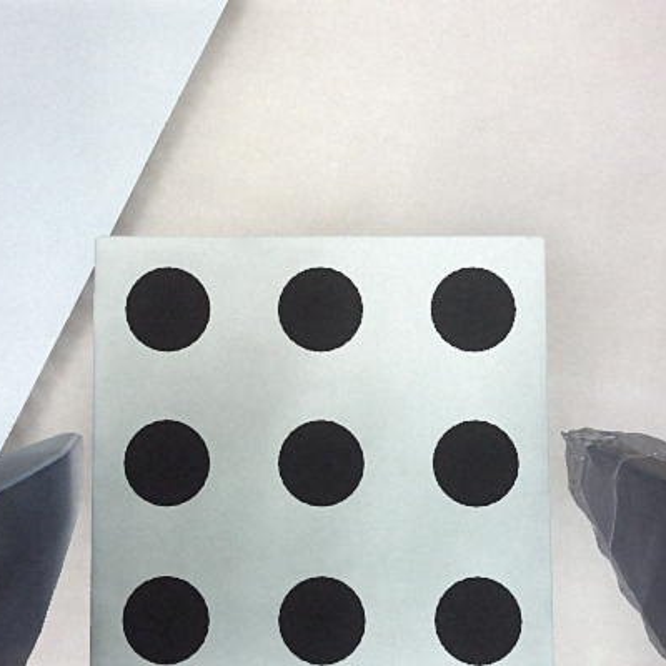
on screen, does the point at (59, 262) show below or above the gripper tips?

Above

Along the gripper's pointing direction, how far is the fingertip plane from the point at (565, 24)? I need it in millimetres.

59

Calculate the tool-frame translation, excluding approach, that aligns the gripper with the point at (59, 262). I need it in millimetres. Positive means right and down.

-50, -25

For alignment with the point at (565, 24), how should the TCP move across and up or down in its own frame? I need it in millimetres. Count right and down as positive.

54, -72

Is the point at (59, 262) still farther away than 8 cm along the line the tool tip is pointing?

No

